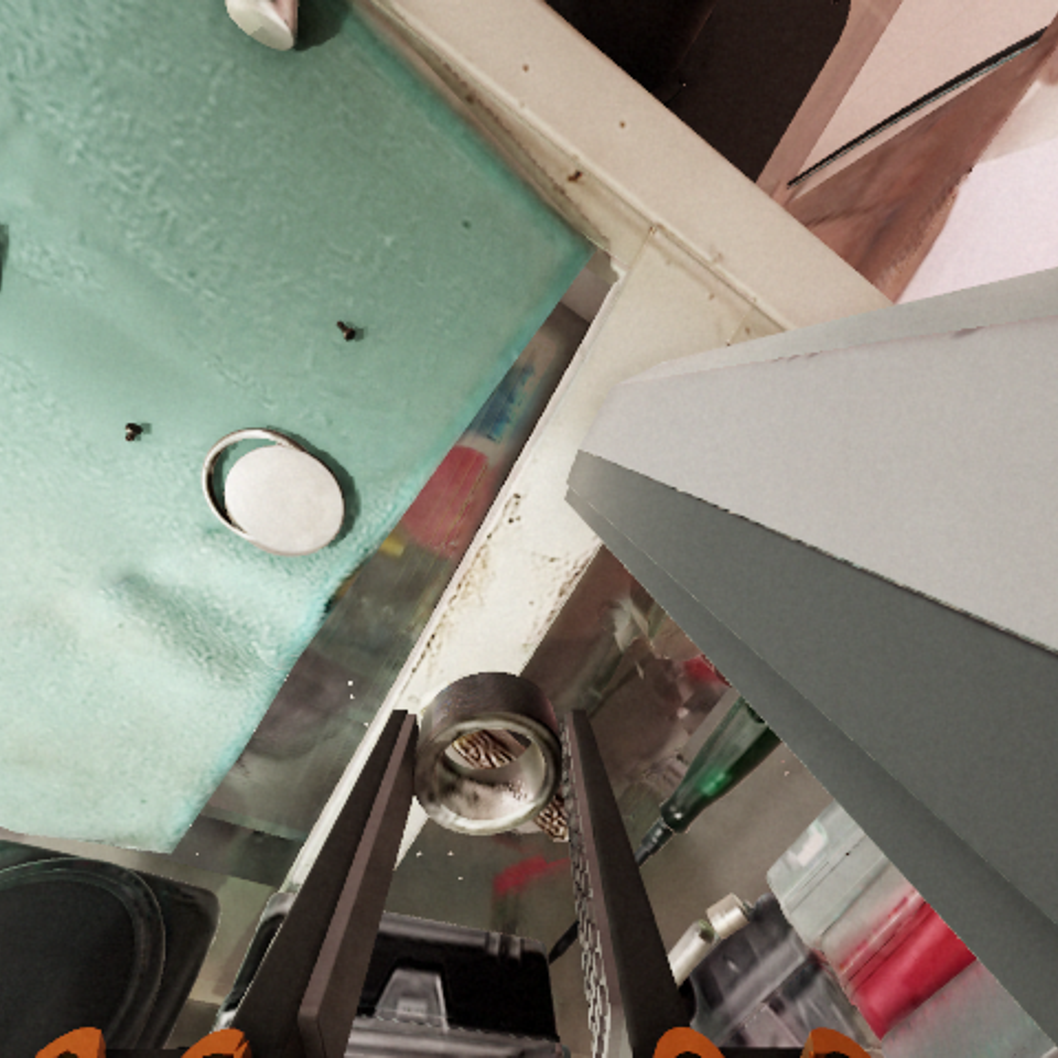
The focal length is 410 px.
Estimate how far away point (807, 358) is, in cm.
5.8
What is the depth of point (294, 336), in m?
0.13
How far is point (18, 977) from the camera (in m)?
0.14
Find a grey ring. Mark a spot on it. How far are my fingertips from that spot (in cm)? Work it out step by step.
Where the fingertips would meet: pixel (490, 738), depth ≈ 12.4 cm
Grey ring: pixel (439, 779), depth ≈ 12.0 cm
Ahead = object depth − fingertip depth = 12.0 − 12.4 = -0.4 cm
Right of the fingertips ≈ -1.5 cm
Down from the fingertips ≈ 1.1 cm
Distance = √(ahead² + right² + down²) = √((-0.4)² + (-1.5)² + 1.1²) = 1.9 cm
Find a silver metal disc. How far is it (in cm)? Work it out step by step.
Pixel: (300, 486)
Edges: (243, 537), (303, 447)
Span in the image = √((303 − 243)² + (537 − 447)²) = 108 px
Physical span ≈ 3.9 cm
Depth = focal length × physical span ÷ span in the image = 410 × 3.9 ÷ 108 = 14.8 cm
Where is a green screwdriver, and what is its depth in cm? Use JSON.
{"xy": [746, 743], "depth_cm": 17.4}
